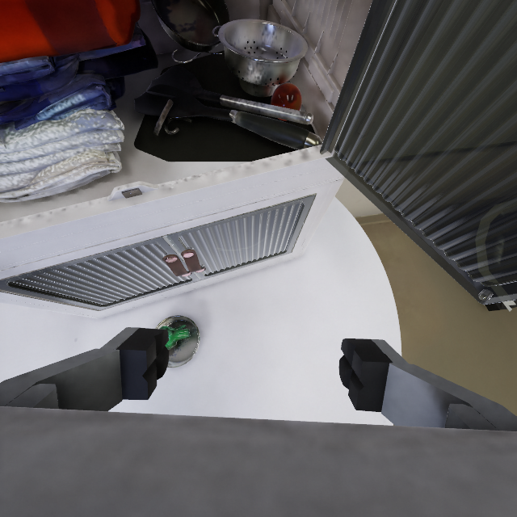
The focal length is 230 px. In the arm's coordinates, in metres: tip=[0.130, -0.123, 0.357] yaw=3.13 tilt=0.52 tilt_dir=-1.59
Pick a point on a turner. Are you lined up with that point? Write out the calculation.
Turner: at (173, 74)
Going straight down, the gripper lands at: (253, 343)
Error right in the picture ≈ -0.126 m
Error up in the picture ≈ 0.329 m
Picture right, in the arm's axes = (cos(yaw), sin(yaw)) = (cos(3.13), sin(3.13)) = (-1.000, 0.012)
Picture up, in the arm's axes = (-sin(yaw), cos(yaw)) = (-0.012, -1.000)
Move = error right · picture right + error up · picture up = -0.126 · (-1.000, 0.012) + 0.329 · (-0.012, -1.000) = (0.122, -0.331) m
Target = tip + move = (0.130, -0.123) + (0.122, -0.331) = (0.252, -0.454) m
Distance to move = √(0.122² + (-0.331)²) = 0.353 m
Lined up (within 0.02 m)? 0.353 ≥ 0.02, so no
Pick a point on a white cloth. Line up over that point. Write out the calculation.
White cloth: at (63, 152)
Going straight down, the gripper lands at: (253, 343)
Error right in the picture ≈ -0.185 m
Error up in the picture ≈ 0.158 m
Picture right, in the arm's axes = (cos(yaw), sin(yaw)) = (cos(3.13), sin(3.13)) = (-1.000, 0.012)
Picture up, in the arm's axes = (-sin(yaw), cos(yaw)) = (-0.012, -1.000)
Move = error right · picture right + error up · picture up = -0.185 · (-1.000, 0.012) + 0.158 · (-0.012, -1.000) = (0.183, -0.160) m
Target = tip + move = (0.130, -0.123) + (0.183, -0.160) = (0.313, -0.283) m
Distance to move = √(0.183² + (-0.160)²) = 0.243 m
Lined up to begin with (within 0.02 m)? 0.243 ≥ 0.02, so no
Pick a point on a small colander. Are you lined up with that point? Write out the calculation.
Small colander: at (253, 44)
Going straight down, the gripper lands at: (253, 343)
Error right in the picture ≈ -0.021 m
Error up in the picture ≈ 0.363 m
Picture right, in the arm's axes = (cos(yaw), sin(yaw)) = (cos(3.13), sin(3.13)) = (-1.000, 0.012)
Picture up, in the arm's axes = (-sin(yaw), cos(yaw)) = (-0.012, -1.000)
Move = error right · picture right + error up · picture up = -0.021 · (-1.000, 0.012) + 0.363 · (-0.012, -1.000) = (0.017, -0.363) m
Target = tip + move = (0.130, -0.123) + (0.017, -0.363) = (0.147, -0.486) m
Distance to move = √(0.017² + (-0.363)²) = 0.363 m
Lined up (within 0.02 m)? 0.363 ≥ 0.02, so no
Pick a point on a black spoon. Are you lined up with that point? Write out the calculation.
Black spoon: at (189, 107)
Going straight down, the gripper lands at: (253, 343)
Error right in the picture ≈ -0.093 m
Error up in the picture ≈ 0.264 m
Picture right, in the arm's axes = (cos(yaw), sin(yaw)) = (cos(3.13), sin(3.13)) = (-1.000, 0.012)
Picture up, in the arm's axes = (-sin(yaw), cos(yaw)) = (-0.012, -1.000)
Move = error right · picture right + error up · picture up = -0.093 · (-1.000, 0.012) + 0.264 · (-0.012, -1.000) = (0.090, -0.265) m
Target = tip + move = (0.130, -0.123) + (0.090, -0.265) = (0.220, -0.388) m
Distance to move = √(0.090² + (-0.265)²) = 0.280 m
Lined up (within 0.02 m)? 0.280 ≥ 0.02, so no
